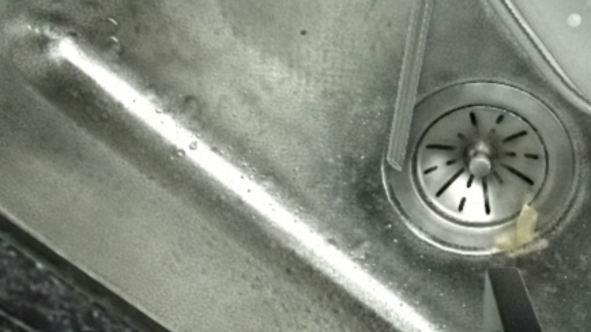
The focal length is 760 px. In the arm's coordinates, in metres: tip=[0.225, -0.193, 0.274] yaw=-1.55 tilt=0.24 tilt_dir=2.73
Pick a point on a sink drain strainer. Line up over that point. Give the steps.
Sink drain strainer: pixel (478, 161)
Spot straight below the gripper: (528, 7)
Error right in the picture ≈ -0.016 m
Error up in the picture ≈ -0.113 m
Picture right, in the arm's axes = (cos(yaw), sin(yaw)) = (cos(-1.55), sin(-1.55)) = (0.021, -1.000)
Picture up, in the arm's axes = (-sin(yaw), cos(yaw)) = (1.000, 0.021)
Move = error right · picture right + error up · picture up = -0.016 · (0.021, -1.000) + (-0.113) · (1.000, 0.021) = (-0.113, 0.014) m
New position = tip + move = (0.225, -0.193) + (-0.113, 0.014) = (0.112, -0.179) m
Length of the move = √((-0.113)² + 0.014²) = 0.114 m
Lined up to begin with (within 0.02 m)? 0.114 ≥ 0.02, so no
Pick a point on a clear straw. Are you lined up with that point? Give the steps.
Clear straw: pixel (401, 113)
Spot straight below the gripper: (528, 7)
Error right in the picture ≈ -0.064 m
Error up in the picture ≈ -0.077 m
Picture right, in the arm's axes = (cos(yaw), sin(yaw)) = (cos(-1.55), sin(-1.55)) = (0.021, -1.000)
Picture up, in the arm's axes = (-sin(yaw), cos(yaw)) = (1.000, 0.021)
Move = error right · picture right + error up · picture up = -0.064 · (0.021, -1.000) + (-0.077) · (1.000, 0.021) = (-0.078, 0.062) m
New position = tip + move = (0.225, -0.193) + (-0.078, 0.062) = (0.147, -0.131) m
Length of the move = √((-0.078)² + 0.062²) = 0.100 m
Lined up (within 0.02 m)? 0.100 ≥ 0.02, so no
